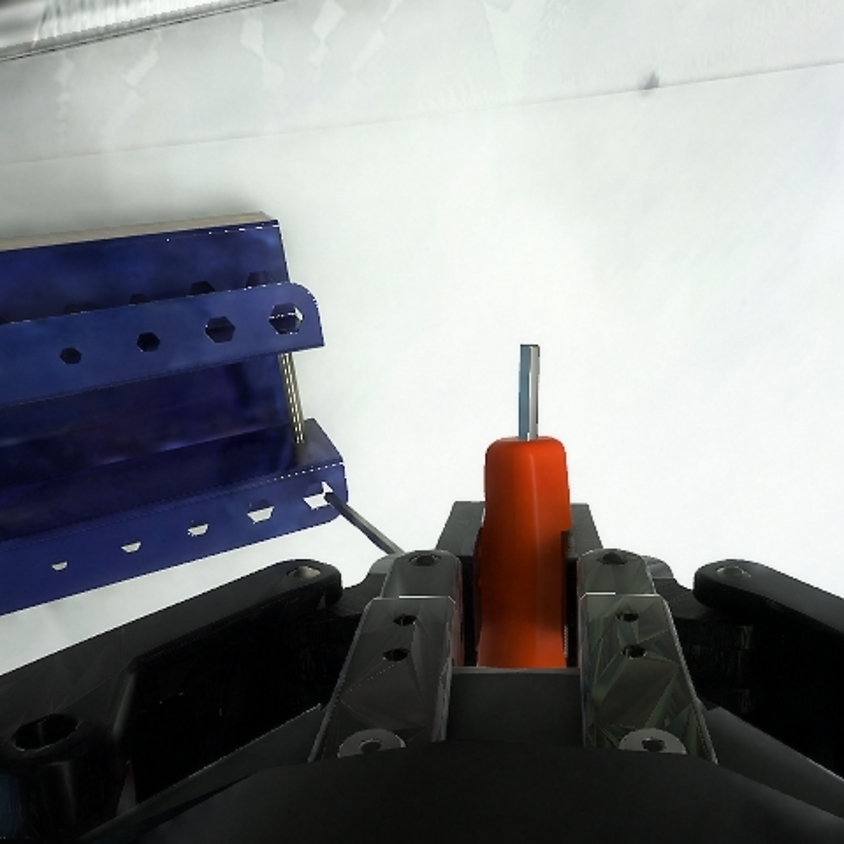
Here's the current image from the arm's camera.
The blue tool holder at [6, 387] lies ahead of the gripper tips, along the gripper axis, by 2.2in.
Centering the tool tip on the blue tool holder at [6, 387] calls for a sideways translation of 6.0in to the left.
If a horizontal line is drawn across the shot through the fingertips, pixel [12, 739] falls below it.
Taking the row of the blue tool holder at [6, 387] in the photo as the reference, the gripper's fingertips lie below it.
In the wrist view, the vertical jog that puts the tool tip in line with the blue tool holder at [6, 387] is 1.1in up.
